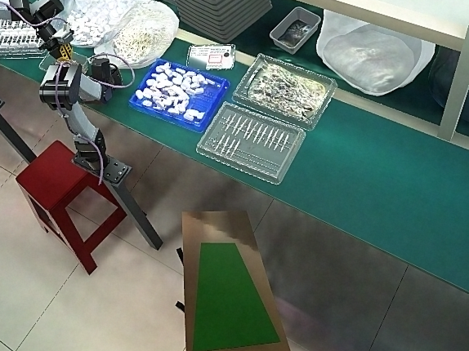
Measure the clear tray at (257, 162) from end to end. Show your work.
Real span: about 30.1 cm
Edges: (210, 124), (294, 159)
Span in the image = sqrt((294 - 210)^2 + (159 - 124)^2) = 91 px
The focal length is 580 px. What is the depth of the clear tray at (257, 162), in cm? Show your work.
Depth = focal length * real span / span in the image = 580 * 30.1 / 91 = 191.8 cm
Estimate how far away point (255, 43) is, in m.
2.105
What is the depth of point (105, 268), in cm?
252.1
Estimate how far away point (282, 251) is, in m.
2.425
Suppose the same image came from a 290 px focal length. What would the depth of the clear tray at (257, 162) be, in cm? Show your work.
Depth = focal length * real span / span in the image = 290 * 30.1 / 91 = 95.9 cm
